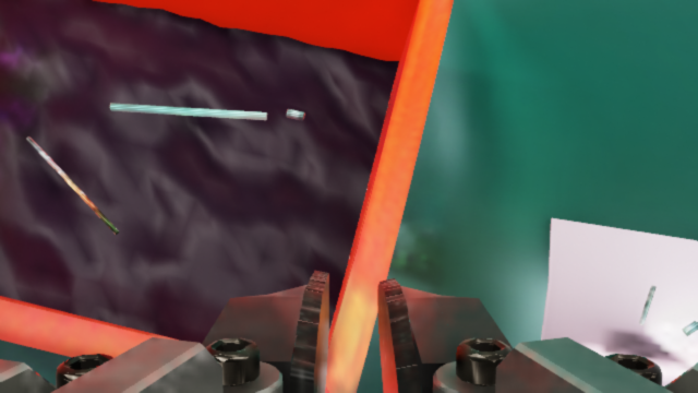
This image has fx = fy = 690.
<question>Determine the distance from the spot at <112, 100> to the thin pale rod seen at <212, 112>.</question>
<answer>Around 35 mm.</answer>
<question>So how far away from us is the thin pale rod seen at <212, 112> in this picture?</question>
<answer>Around 230 mm.</answer>
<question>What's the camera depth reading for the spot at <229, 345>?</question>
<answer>Around 69 mm.</answer>
